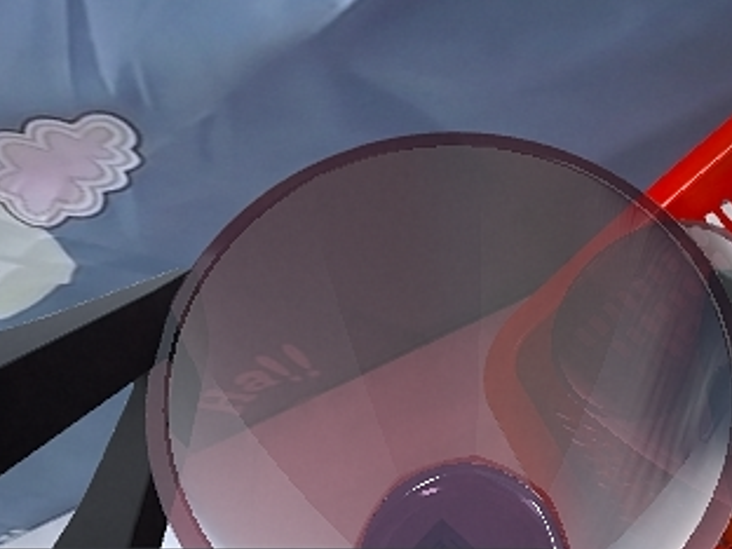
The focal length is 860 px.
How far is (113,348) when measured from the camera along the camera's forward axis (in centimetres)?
10.1

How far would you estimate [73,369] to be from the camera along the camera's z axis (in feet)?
0.303

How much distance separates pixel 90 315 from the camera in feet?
0.325

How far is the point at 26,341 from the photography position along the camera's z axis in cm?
8.9

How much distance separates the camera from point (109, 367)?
10.0 centimetres

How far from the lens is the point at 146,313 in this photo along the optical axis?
110 mm

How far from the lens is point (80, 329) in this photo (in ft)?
0.307
